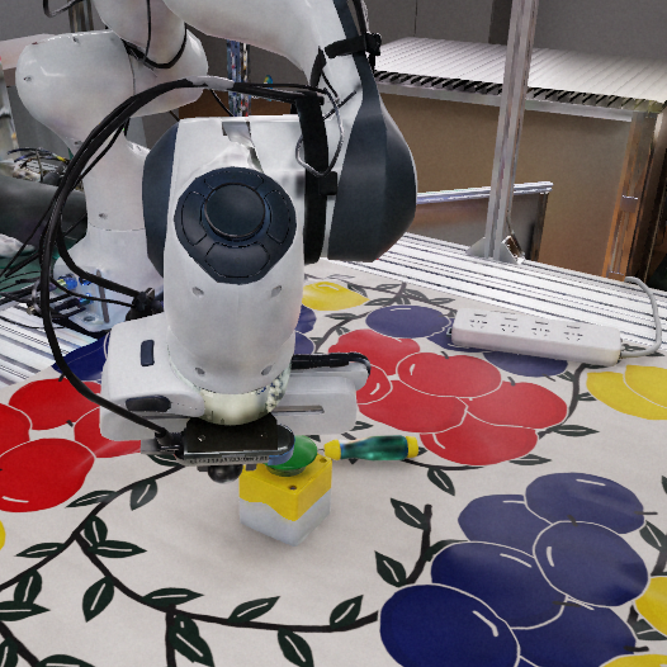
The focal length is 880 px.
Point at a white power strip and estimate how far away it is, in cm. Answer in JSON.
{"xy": [473, 323], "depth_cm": 121.5}
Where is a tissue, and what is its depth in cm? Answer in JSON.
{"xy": [4, 247], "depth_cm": 160.7}
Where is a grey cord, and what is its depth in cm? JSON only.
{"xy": [632, 279], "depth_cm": 136.2}
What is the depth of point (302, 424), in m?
0.684
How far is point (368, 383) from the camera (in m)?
1.133
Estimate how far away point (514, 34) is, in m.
1.305
